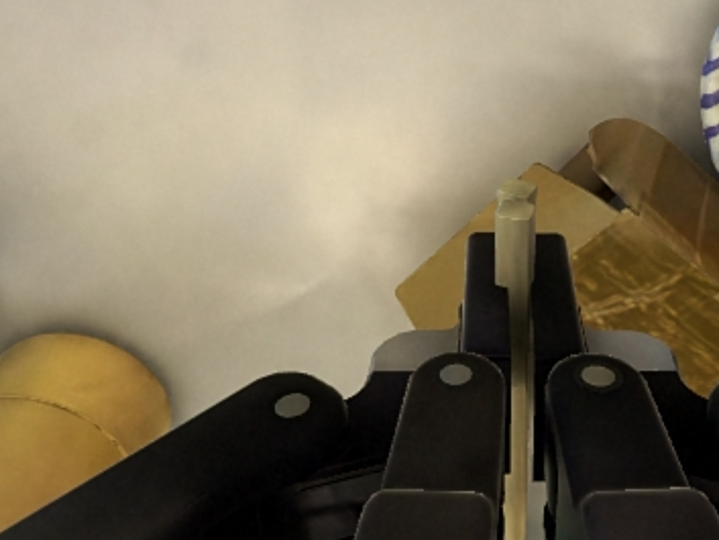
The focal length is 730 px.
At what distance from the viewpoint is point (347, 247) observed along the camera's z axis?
364mm

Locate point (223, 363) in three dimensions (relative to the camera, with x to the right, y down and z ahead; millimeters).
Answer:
(-68, 47, 414)

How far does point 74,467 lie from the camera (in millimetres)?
360

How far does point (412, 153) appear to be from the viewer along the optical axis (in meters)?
0.331

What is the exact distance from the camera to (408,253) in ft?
1.184

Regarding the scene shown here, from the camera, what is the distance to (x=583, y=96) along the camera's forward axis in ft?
0.997

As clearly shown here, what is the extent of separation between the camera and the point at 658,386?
9.1 centimetres

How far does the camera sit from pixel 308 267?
373 millimetres

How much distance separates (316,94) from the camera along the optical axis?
0.323 metres

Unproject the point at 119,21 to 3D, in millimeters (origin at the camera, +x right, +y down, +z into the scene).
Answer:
(-98, -105, 319)

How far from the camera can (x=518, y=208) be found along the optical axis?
103 millimetres

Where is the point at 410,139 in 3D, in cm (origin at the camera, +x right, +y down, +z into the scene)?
(2.4, -5.9, 32.8)

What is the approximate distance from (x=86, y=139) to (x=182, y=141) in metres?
0.043
